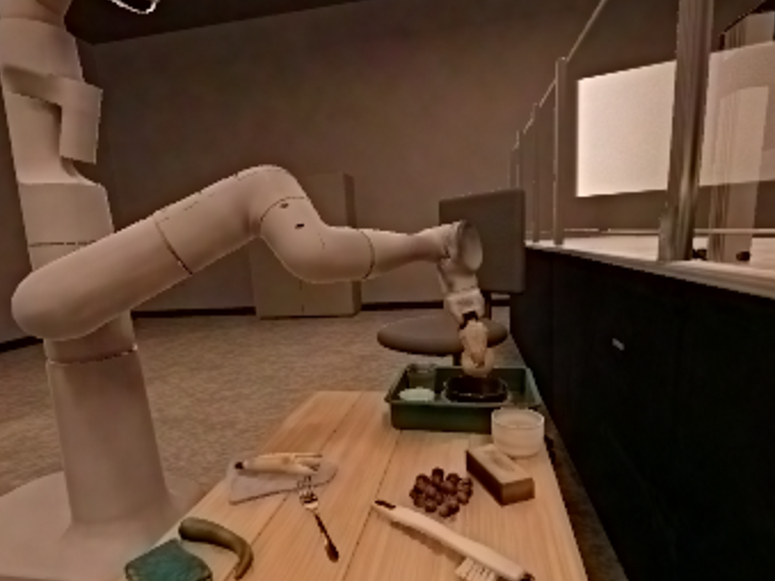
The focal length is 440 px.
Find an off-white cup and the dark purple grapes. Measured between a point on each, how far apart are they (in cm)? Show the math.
Off-white cup: at (508, 431), depth ≈ 81.9 cm
Dark purple grapes: at (430, 504), depth ≈ 67.7 cm
Difference in the image plane ≈ 17.8 cm
Depth difference = 81.9 − 67.7 = 14.2 cm
Distance = √(difference in the image plane² + depth difference²) = √(17.8² + 14.2²) = 22.8 cm
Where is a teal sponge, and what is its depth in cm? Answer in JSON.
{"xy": [174, 572], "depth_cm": 56.3}
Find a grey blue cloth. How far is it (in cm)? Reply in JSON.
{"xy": [257, 488], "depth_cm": 77.1}
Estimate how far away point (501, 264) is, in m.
1.690
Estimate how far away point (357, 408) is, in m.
1.133
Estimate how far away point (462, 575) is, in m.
0.538
